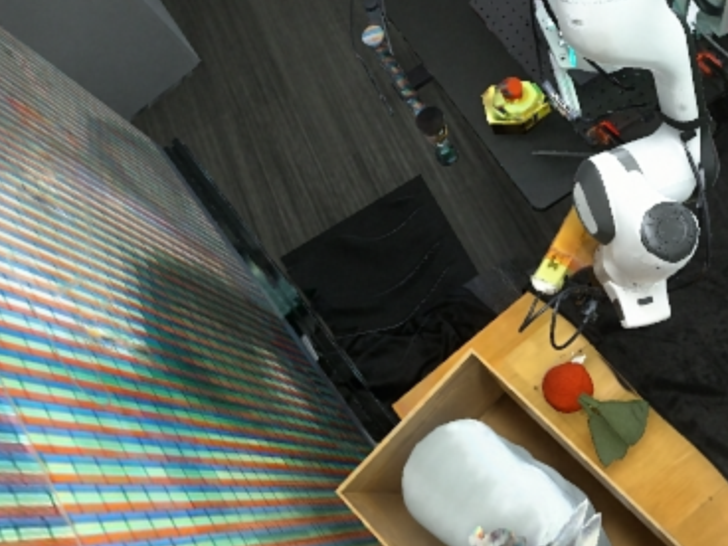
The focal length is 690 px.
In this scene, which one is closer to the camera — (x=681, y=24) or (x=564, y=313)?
(x=681, y=24)

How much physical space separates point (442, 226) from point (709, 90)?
115.0 cm

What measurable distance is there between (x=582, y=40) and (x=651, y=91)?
65.0cm

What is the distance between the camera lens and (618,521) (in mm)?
1109

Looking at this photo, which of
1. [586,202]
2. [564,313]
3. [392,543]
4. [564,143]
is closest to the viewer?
[586,202]

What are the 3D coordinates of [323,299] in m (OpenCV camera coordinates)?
(-0.137, 0.090, 2.379)

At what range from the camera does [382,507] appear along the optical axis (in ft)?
3.443

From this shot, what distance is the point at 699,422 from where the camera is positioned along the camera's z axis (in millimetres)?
1113

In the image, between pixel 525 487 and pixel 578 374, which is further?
pixel 578 374

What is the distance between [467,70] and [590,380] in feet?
2.289

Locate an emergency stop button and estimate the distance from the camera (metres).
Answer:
(513,97), 1.279 metres

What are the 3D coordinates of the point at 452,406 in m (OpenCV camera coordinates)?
(0.134, 0.203, 1.058)

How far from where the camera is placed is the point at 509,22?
1.436 meters

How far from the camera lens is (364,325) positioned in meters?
2.318

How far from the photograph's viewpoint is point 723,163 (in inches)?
48.04

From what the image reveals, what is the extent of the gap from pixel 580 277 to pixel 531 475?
474 millimetres

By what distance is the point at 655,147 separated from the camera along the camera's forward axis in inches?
33.18

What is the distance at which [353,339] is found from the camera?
7.516 feet
